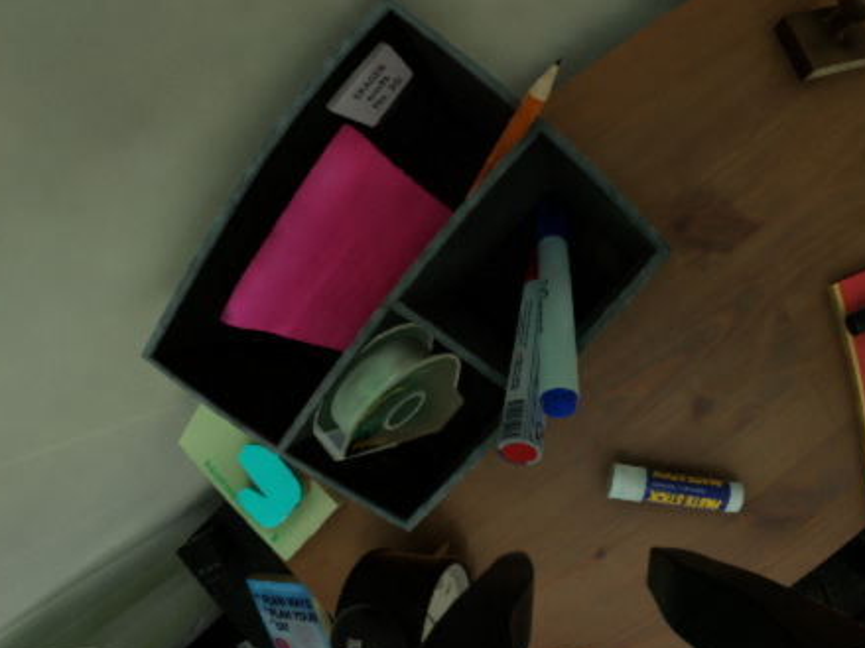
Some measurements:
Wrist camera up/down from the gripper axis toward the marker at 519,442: up
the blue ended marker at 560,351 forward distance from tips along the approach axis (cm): 4
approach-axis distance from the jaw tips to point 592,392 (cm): 13
